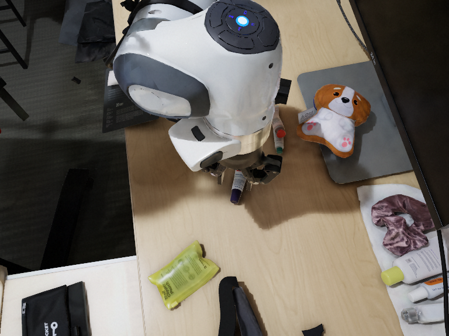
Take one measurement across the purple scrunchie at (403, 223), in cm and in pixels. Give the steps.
Actual span: about 9.2 cm
Opposite edges: (392, 195), (414, 250)
Apparent span = sqrt((414 - 392)^2 + (250 - 195)^2) = 59 px
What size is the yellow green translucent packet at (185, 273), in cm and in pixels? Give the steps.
Actual span: about 8.8 cm
Opposite edges: (159, 293), (205, 258)
Apparent span = sqrt((205 - 159)^2 + (293 - 258)^2) = 58 px
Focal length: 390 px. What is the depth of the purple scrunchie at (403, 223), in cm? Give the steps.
Distance from the camera = focal length * actual span / apparent span = 390 * 9.2 / 59 = 60.8 cm
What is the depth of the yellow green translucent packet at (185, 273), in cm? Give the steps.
Distance from the camera = focal length * actual span / apparent span = 390 * 8.8 / 58 = 59.2 cm
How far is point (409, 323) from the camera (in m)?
0.576
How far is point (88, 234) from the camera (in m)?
1.455
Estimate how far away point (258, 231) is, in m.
0.650
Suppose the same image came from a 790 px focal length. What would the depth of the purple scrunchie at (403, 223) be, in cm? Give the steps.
Distance from the camera = focal length * actual span / apparent span = 790 * 9.2 / 59 = 123.2 cm
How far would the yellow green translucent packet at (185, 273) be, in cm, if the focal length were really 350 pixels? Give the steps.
Distance from the camera = focal length * actual span / apparent span = 350 * 8.8 / 58 = 53.1 cm
